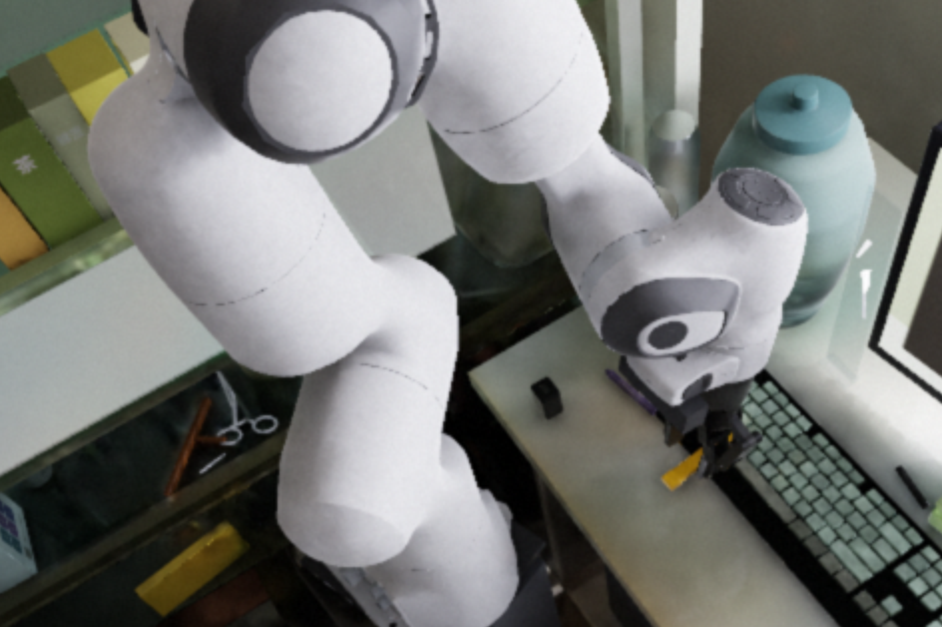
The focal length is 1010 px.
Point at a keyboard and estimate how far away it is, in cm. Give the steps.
Pixel: (911, 578)
Edges: (816, 599), (904, 513)
Apparent size = sqrt((904 - 816)^2 + (599 - 513)^2) = 123 px
Physical size ≈ 12.8 cm
Depth = focal length * physical size / apparent size = 1010 * 12.8 / 123 = 105.1 cm
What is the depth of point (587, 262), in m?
0.796
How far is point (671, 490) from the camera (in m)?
1.061
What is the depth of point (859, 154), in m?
0.953
